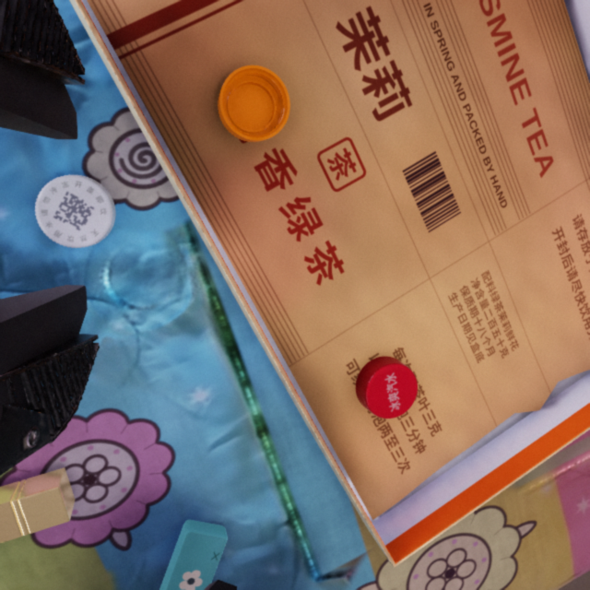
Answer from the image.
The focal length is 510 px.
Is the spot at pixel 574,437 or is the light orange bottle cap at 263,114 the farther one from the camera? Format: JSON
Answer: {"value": "spot at pixel 574,437"}
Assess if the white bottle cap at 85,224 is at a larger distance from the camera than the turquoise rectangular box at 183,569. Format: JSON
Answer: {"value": false}
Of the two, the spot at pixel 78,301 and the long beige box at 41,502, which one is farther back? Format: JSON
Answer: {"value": "long beige box at 41,502"}
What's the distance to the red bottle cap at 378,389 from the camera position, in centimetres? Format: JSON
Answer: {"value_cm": 26}
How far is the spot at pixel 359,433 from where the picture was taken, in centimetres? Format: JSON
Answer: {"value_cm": 28}
